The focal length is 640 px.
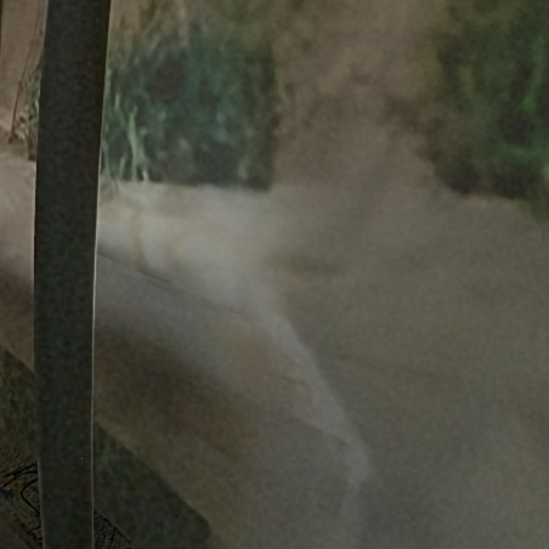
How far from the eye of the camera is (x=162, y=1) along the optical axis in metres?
0.289

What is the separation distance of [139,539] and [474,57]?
11.85 inches

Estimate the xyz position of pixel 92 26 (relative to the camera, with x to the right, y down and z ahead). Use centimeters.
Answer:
(-6.3, -8.5, 20.2)

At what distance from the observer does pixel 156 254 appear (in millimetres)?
294

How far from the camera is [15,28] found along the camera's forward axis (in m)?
0.413

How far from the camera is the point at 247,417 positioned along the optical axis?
0.270 meters

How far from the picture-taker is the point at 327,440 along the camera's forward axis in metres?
0.242

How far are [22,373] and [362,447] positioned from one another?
26.0 centimetres

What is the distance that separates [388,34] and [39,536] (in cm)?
137.9

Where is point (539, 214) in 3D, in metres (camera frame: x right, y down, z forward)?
(0.088, -0.017, 0.200)

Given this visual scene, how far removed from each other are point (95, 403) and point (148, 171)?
141mm

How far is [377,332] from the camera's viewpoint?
224 mm

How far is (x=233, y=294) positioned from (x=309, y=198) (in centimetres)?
5.2

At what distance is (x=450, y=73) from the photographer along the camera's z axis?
0.213m

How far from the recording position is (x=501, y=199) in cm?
20.8

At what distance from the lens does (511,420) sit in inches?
7.60

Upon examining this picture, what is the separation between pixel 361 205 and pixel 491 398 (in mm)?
82

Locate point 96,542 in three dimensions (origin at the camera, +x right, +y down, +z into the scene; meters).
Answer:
(-0.377, 0.607, 1.306)
